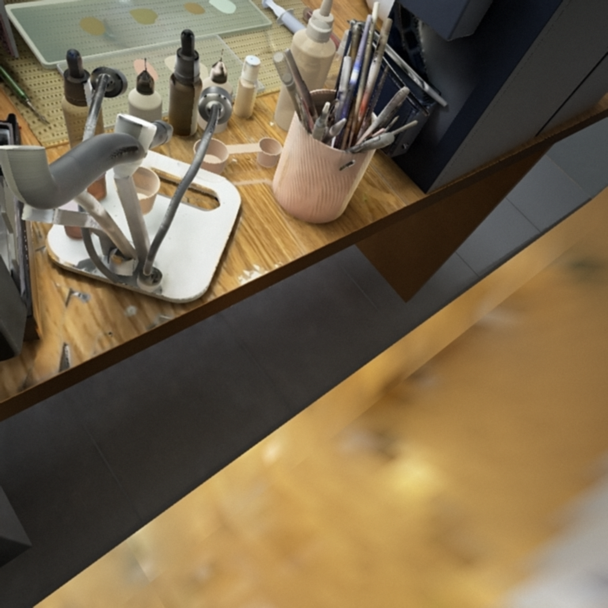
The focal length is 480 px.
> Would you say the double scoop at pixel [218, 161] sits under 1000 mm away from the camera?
Yes
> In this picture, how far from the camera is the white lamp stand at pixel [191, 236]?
422 mm
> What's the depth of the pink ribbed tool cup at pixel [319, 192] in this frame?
441 mm
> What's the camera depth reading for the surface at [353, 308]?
1368 mm
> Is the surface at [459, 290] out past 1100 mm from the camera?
Yes
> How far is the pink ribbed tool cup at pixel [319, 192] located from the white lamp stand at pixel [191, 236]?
122 mm
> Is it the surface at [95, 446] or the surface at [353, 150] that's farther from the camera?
The surface at [95, 446]
